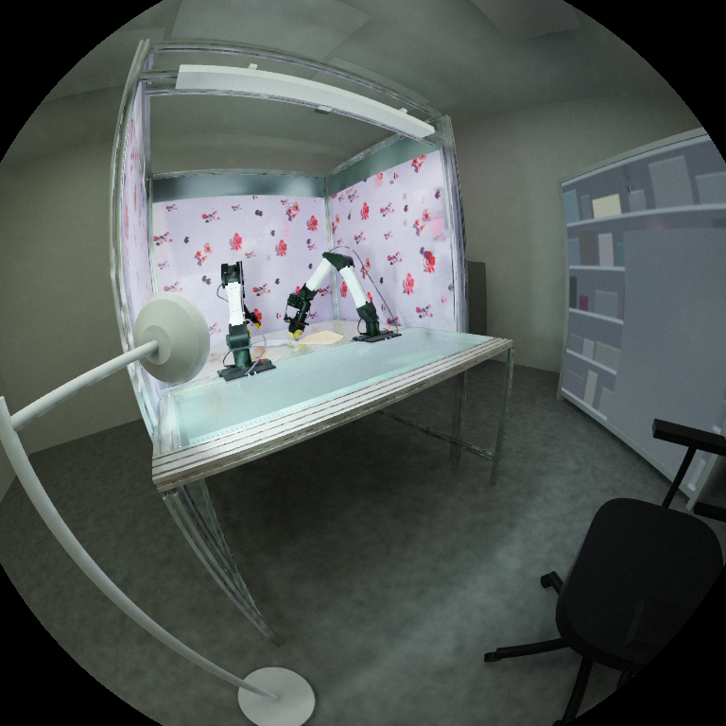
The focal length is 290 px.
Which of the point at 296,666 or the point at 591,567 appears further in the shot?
the point at 296,666

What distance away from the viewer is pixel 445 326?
137.4cm

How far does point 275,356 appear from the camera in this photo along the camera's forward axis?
43.99 inches

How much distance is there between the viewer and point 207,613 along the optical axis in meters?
0.66

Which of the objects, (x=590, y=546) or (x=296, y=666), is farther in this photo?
(x=296, y=666)

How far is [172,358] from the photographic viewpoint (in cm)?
35.4

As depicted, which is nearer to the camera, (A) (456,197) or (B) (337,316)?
(A) (456,197)

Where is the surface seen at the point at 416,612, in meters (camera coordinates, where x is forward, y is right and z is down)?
(0.713, 0.185, 0.865)

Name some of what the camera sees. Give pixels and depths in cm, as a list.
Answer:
- lamp (181, 327): 35.2 cm

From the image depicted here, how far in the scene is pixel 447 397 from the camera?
2435 millimetres

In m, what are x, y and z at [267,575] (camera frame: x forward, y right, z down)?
(0.891, -0.386, 0.862)

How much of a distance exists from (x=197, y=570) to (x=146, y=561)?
30.3cm

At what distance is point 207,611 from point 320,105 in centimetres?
189.7

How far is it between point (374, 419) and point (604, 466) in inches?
66.21

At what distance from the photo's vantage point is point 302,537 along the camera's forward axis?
3.627 ft

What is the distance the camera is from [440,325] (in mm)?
1395

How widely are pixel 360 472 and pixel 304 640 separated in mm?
1009

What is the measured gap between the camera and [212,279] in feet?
4.95
